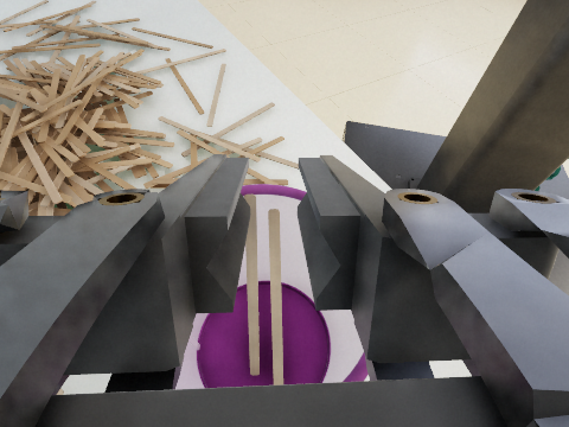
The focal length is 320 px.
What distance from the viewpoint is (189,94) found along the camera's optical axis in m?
0.329

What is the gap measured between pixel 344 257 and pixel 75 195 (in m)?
0.240

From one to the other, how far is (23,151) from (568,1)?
57.3 cm

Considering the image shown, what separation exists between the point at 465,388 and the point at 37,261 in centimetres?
3.8

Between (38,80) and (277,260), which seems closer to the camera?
(277,260)

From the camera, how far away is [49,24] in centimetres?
39.5

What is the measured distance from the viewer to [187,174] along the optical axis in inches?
3.22

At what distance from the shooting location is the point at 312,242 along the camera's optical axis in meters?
0.083

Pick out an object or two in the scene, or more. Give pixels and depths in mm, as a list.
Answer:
- wooden stick (216, 93): 331 mm

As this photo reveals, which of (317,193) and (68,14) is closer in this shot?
(317,193)

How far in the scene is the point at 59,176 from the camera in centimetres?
23.8

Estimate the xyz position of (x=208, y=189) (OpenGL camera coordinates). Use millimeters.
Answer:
(-17, 6, -73)

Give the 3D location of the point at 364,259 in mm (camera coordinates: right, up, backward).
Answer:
(14, -8, -56)

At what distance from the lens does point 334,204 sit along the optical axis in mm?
64

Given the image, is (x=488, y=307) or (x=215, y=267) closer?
(x=488, y=307)

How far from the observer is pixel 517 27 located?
442mm

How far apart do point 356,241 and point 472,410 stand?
0.040 meters

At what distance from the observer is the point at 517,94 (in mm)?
419
